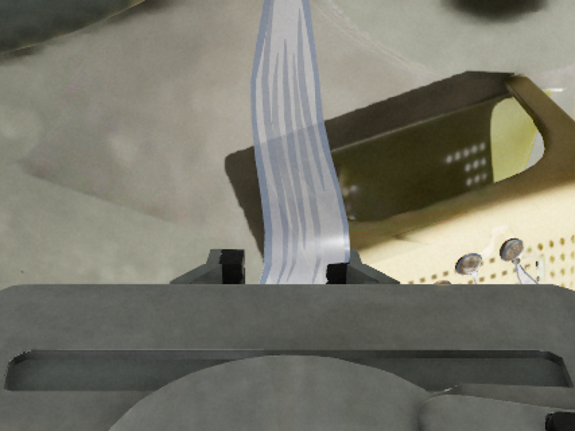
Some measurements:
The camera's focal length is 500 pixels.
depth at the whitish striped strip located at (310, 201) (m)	0.192
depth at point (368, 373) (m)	0.089
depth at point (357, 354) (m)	0.134
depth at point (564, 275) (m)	0.478
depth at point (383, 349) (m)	0.134
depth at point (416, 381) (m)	0.126
